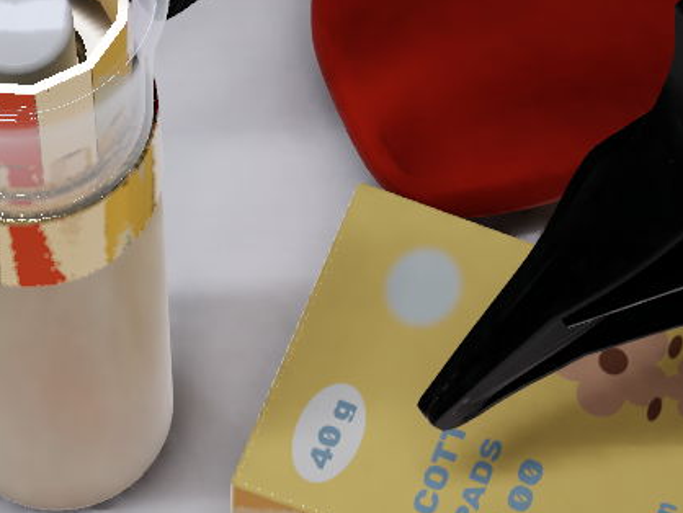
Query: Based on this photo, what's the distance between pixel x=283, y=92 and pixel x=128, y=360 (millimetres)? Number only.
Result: 107
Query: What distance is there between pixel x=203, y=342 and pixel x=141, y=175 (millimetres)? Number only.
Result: 125
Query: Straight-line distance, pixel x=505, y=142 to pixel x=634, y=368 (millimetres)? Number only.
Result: 59
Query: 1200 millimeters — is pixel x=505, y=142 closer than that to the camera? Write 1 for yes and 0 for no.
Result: 1
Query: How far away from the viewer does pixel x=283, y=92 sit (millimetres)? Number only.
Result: 650
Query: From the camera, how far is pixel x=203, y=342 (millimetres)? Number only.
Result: 626
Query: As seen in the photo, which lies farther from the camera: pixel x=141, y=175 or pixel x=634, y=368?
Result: pixel x=634, y=368
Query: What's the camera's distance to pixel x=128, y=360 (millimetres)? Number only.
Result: 559
